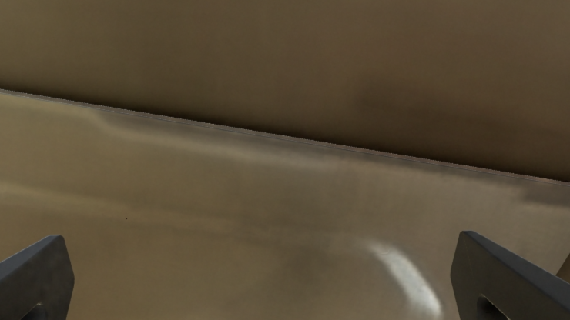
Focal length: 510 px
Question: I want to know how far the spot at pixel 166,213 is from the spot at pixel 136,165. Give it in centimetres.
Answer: 1.9

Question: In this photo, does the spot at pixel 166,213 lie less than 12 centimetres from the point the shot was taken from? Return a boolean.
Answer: False

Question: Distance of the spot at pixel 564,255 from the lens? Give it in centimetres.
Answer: 17.3

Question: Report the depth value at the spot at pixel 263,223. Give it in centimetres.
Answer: 16.4

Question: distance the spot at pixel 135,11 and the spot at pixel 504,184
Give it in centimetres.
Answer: 12.0

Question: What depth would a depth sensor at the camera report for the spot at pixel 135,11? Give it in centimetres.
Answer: 13.6

